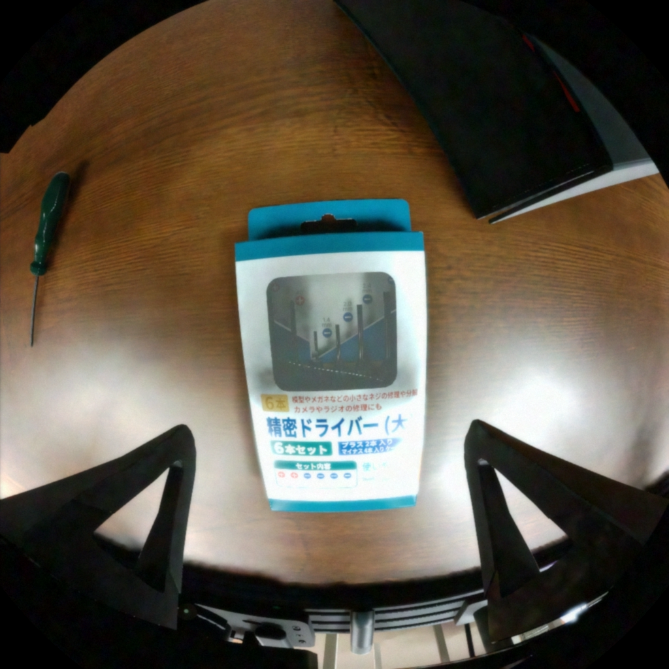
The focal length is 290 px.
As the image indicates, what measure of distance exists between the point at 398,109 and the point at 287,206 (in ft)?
0.260

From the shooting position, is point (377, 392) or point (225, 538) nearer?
point (377, 392)

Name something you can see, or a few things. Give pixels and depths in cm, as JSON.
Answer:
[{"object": "green handled screwdriver", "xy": [53, 195], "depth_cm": 10.6}]

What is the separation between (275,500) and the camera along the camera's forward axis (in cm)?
12.8

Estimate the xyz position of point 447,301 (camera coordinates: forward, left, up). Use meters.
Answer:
(0.130, -0.054, 0.016)

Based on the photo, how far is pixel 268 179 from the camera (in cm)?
12.3

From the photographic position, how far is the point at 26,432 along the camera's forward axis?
0.518 ft

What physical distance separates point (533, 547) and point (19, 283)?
0.496 metres

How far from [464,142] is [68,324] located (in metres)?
0.255

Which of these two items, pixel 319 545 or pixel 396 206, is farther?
pixel 319 545

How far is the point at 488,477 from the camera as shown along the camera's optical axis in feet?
0.258

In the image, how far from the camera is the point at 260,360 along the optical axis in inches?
4.54

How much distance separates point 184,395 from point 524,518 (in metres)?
0.251

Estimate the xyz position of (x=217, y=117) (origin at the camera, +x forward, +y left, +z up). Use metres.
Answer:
(0.116, 0.063, 0.118)

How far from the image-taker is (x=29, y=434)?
0.158 meters

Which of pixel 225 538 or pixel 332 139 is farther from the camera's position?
pixel 225 538

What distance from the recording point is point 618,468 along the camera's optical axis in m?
0.148

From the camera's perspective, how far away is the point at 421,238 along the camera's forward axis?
0.106 metres
